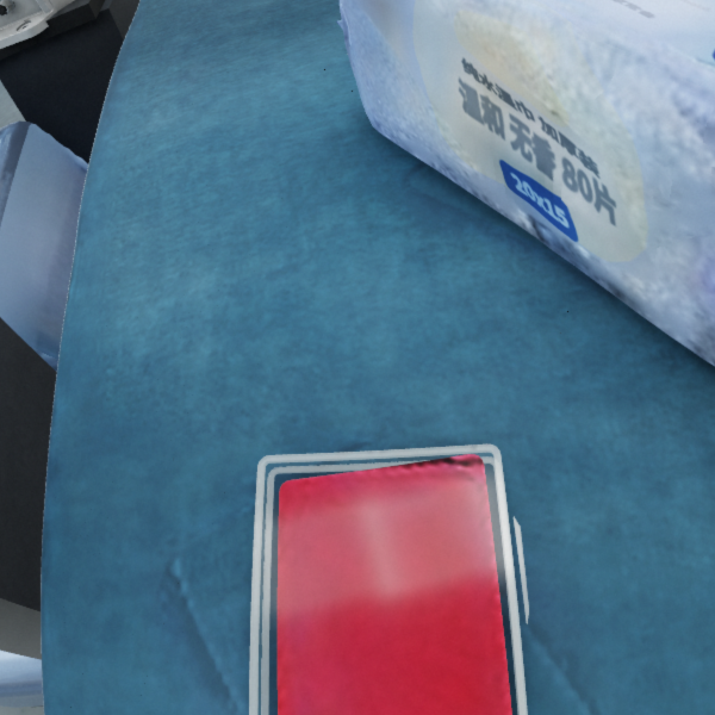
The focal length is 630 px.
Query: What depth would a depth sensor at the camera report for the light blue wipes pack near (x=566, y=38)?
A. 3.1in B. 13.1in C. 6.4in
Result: C
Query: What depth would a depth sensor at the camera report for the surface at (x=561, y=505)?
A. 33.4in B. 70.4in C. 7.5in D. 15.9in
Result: C
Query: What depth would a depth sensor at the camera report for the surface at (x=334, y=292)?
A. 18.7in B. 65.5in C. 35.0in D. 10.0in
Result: D
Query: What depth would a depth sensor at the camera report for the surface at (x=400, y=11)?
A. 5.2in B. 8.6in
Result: B
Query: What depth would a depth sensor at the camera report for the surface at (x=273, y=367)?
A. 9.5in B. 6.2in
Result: A
